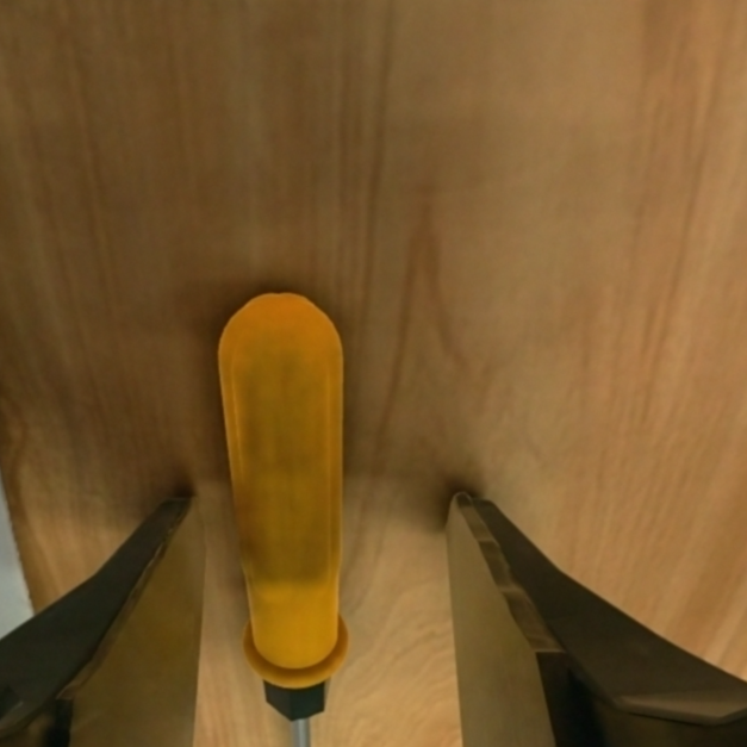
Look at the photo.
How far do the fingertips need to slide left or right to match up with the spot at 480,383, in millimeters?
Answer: 24 millimeters right or so.
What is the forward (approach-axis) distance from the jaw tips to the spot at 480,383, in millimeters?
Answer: Around 7 millimeters forward.
